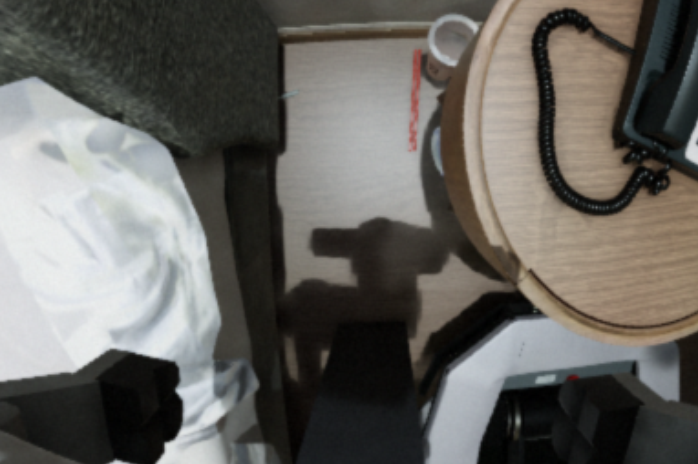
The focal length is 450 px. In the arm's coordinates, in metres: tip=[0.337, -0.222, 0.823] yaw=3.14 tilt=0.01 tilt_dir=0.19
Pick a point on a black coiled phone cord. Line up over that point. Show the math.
Black coiled phone cord: pixel (547, 156)
Where the gripper would land: (383, 191)
Gap right in the image ≈ 0.130 m
Gap up in the image ≈ 0.063 m
Image right, in the arm's axes = (cos(yaw), sin(yaw)) = (cos(3.14), sin(3.14)) = (-1.000, 0.002)
Image up, in the arm's axes = (-sin(yaw), cos(yaw)) = (-0.002, -1.000)
Move = gap right · image right + gap up · image up = 0.130 · (-1.000, 0.002) + 0.063 · (-0.002, -1.000) = (-0.130, -0.063) m
New position = tip + move = (0.337, -0.222) + (-0.130, -0.063) = (0.207, -0.285) m
Distance to move = √((-0.130)² + (-0.063)²) = 0.144 m
Lined up to begin with (within 0.02 m)? 0.144 ≥ 0.02, so no
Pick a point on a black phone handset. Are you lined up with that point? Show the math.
Black phone handset: pixel (682, 105)
Where the gripper would land: (383, 191)
Gap right in the image ≈ 0.228 m
Gap up in the image ≈ 0.106 m
Image right, in the arm's axes = (cos(yaw), sin(yaw)) = (cos(3.14), sin(3.14)) = (-1.000, 0.002)
Image up, in the arm's axes = (-sin(yaw), cos(yaw)) = (-0.002, -1.000)
Move = gap right · image right + gap up · image up = 0.228 · (-1.000, 0.002) + 0.106 · (-0.002, -1.000) = (-0.228, -0.106) m
New position = tip + move = (0.337, -0.222) + (-0.228, -0.106) = (0.109, -0.328) m
Distance to move = √((-0.228)² + (-0.106)²) = 0.251 m
Lined up (within 0.02 m)? 0.251 ≥ 0.02, so no
